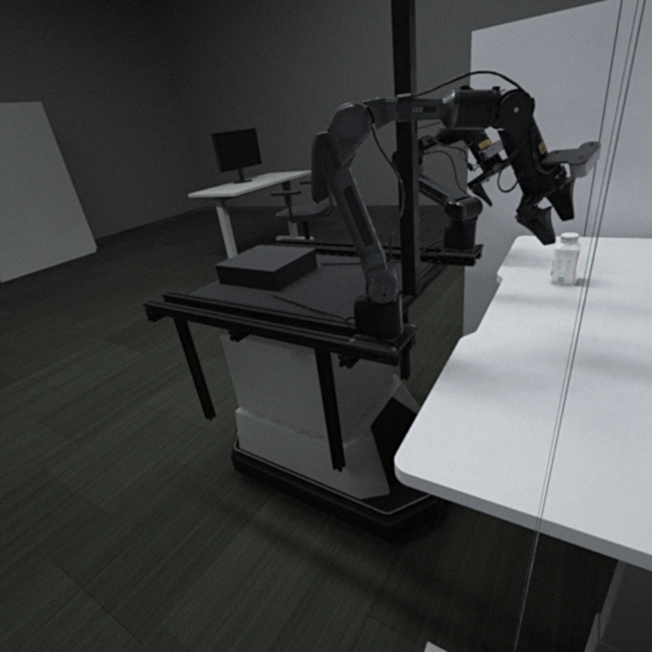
Prompt: Quick one: depth of the yogurt drink bottle near (563,271)?
a) 1.03 m
b) 1.93 m
Response: a)

Prompt: what is distance of the point at (113,467) to the camera
a) 1.73 m
b) 2.70 m
c) 1.10 m
Response: a)

Prompt: What's the distance to the point at (259,356) from the camera position?
a) 1.31 m
b) 2.71 m
Response: a)

Prompt: Can you tell if the point at (212,466) is closer to the camera than the point at (120,651)?
a) Yes
b) No
Response: b)

Prompt: From this vantage point, how far off is the point at (307,563)?
a) 2.25 m
b) 1.24 m
c) 0.69 m
Response: b)

Prompt: Please tell me the depth of the point at (472,605) as seen from the camera.
a) 0.61 m
b) 1.08 m
Response: b)

